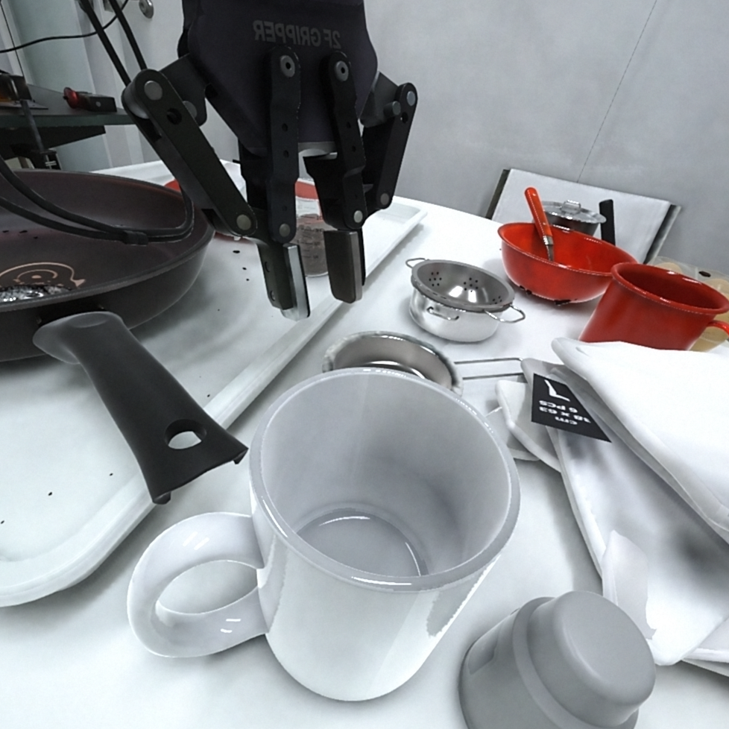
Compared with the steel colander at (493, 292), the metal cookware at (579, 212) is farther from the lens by seventeen centimetres.
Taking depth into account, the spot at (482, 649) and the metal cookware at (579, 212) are fifty-nine centimetres apart.
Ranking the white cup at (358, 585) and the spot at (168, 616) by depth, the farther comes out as the spot at (168, 616).
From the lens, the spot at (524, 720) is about twelve centimetres away.
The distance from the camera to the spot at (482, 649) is fourteen centimetres.
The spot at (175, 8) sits one hundred thirty-seven centimetres from the camera.
